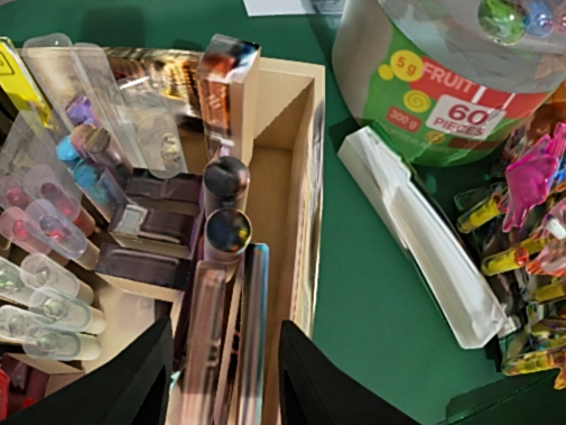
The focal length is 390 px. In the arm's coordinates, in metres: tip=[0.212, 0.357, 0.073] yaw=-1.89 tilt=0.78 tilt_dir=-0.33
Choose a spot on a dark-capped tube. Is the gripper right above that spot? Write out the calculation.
Dark-capped tube: at (228, 233)
Going straight down, the gripper lands at: (227, 340)
Error right in the picture ≈ 0.000 m
Error up in the picture ≈ 0.039 m
Picture right, in the arm's axes = (cos(yaw), sin(yaw)) = (cos(-1.89), sin(-1.89)) = (-0.314, -0.949)
Picture up, in the arm's axes = (-sin(yaw), cos(yaw)) = (0.949, -0.314)
Move = error right × picture right + error up × picture up = 0.000 × (-0.314, -0.949) + 0.039 × (0.949, -0.314) = (0.037, -0.012) m
New position = tip + move = (0.212, 0.357) + (0.037, -0.012) = (0.249, 0.345) m
Distance to move = √(0.037² + (-0.012)²) = 0.039 m
Lined up (within 0.02 m)? 0.039 ≥ 0.02, so no
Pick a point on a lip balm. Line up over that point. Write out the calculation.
Lip balm: at (71, 239)
Going straight down, the gripper lands at: (227, 340)
Error right in the picture ≈ -0.085 m
Error up in the picture ≈ 0.047 m
Picture right, in the arm's axes = (cos(yaw), sin(yaw)) = (cos(-1.89), sin(-1.89)) = (-0.314, -0.949)
Picture up, in the arm's axes = (-sin(yaw), cos(yaw)) = (0.949, -0.314)
Move = error right × picture right + error up × picture up = -0.085 × (-0.314, -0.949) + 0.047 × (0.949, -0.314) = (0.071, 0.066) m
New position = tip + move = (0.212, 0.357) + (0.071, 0.066) = (0.283, 0.423) m
Distance to move = √(0.071² + 0.066²) = 0.097 m
Lined up already (within 0.02 m)? 0.097 ≥ 0.02, so no
